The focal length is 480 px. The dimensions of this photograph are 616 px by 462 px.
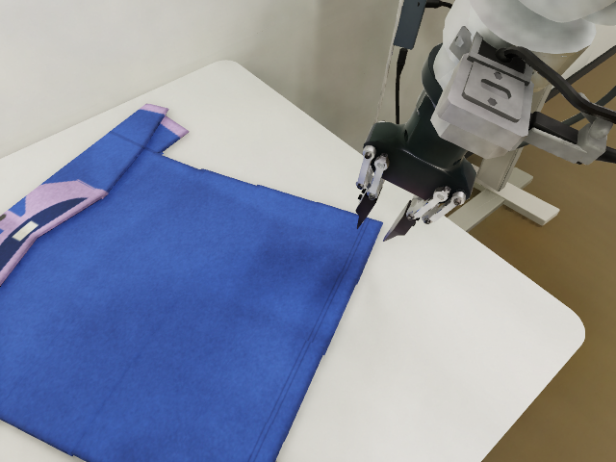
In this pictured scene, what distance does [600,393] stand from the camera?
1.141m

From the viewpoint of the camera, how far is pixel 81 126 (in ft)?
2.052

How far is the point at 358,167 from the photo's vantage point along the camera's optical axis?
1.889ft

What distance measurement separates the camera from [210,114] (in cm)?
64.0

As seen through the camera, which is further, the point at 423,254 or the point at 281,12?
the point at 281,12

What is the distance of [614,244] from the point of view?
141.0 cm

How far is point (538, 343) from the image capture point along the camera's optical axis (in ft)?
1.431

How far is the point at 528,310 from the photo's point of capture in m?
0.457

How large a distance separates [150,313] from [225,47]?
17.46 inches

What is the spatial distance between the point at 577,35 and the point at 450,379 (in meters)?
0.286

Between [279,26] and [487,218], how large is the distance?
3.206 feet

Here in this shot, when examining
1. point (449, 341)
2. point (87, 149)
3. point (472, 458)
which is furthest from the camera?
point (87, 149)

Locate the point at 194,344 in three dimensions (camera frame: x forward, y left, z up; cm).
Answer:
(43.2, 10.3, -10.3)

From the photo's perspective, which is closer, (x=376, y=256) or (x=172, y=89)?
(x=376, y=256)

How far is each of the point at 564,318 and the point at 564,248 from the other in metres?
1.080

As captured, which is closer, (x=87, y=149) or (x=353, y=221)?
(x=353, y=221)

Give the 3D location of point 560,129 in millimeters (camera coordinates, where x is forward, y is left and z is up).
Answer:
(231, -123, 49)

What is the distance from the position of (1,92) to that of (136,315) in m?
0.324

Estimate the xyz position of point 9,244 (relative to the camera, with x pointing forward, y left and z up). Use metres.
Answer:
(0.496, 0.312, -0.015)

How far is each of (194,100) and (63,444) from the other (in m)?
0.449

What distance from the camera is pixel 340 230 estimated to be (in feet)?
1.676

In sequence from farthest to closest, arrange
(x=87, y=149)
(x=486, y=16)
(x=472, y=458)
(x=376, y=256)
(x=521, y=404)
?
(x=87, y=149) → (x=376, y=256) → (x=521, y=404) → (x=472, y=458) → (x=486, y=16)

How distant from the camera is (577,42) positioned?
0.248 m
